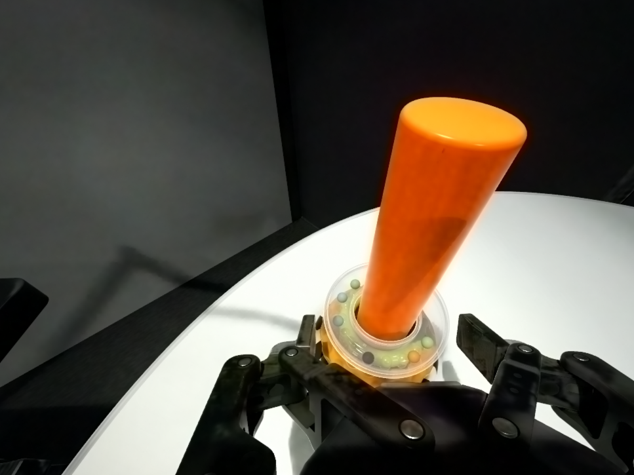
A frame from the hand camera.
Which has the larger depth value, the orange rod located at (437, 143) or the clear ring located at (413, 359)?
the clear ring

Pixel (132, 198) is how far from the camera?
1.275 meters

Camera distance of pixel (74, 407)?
1.154 meters

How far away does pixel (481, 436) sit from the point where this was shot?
0.060 meters

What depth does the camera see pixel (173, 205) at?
1.413 meters

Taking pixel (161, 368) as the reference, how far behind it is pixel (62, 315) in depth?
1.074 meters

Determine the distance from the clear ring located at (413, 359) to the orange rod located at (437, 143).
0.115 meters

